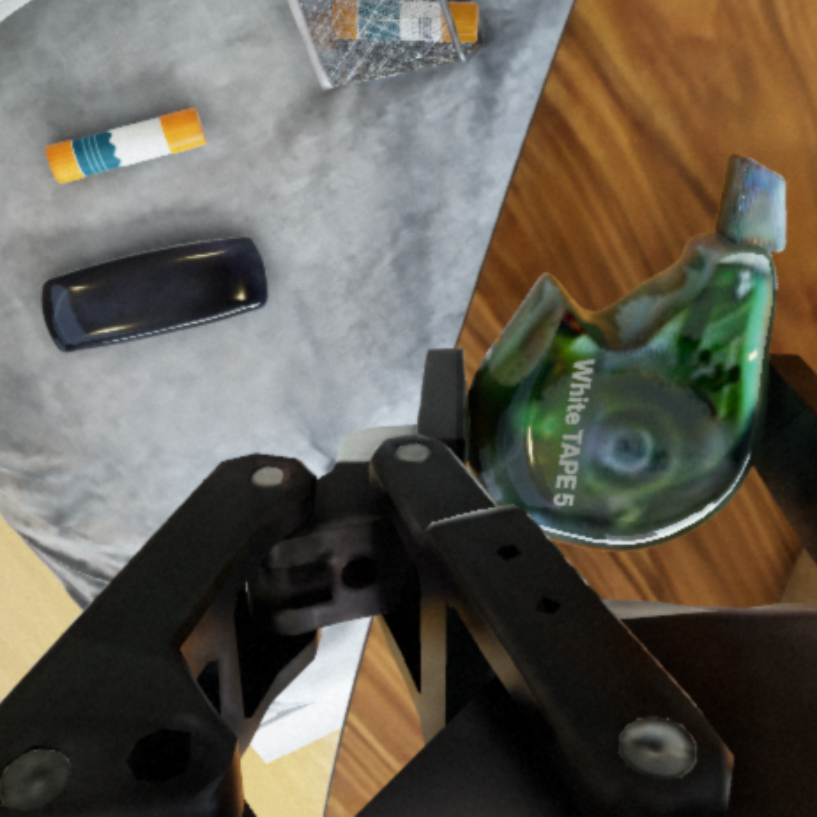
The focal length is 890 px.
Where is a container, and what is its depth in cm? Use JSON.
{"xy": [329, 76], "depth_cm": 62.8}
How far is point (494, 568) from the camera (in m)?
0.090
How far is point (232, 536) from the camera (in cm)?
10.1
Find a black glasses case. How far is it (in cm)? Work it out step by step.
Position in the image: (99, 313)
Endpoints: (44, 318), (266, 268)
Apparent size = sqrt((266 - 44)**2 + (318 - 268)**2) = 228 px
Actual size ~ 16.1 cm
Distance from the camera = focal length * actual size / apparent size = 890 * 16.1 / 228 = 62.8 cm
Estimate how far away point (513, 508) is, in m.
0.101
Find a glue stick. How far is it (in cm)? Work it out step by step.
Position in the image: (75, 165)
Endpoints: (49, 166), (163, 134)
Apparent size = sqrt((163 - 49)**2 + (166 - 134)**2) = 118 px
Actual size ~ 7.8 cm
Distance from the camera = focal length * actual size / apparent size = 890 * 7.8 / 118 = 58.8 cm
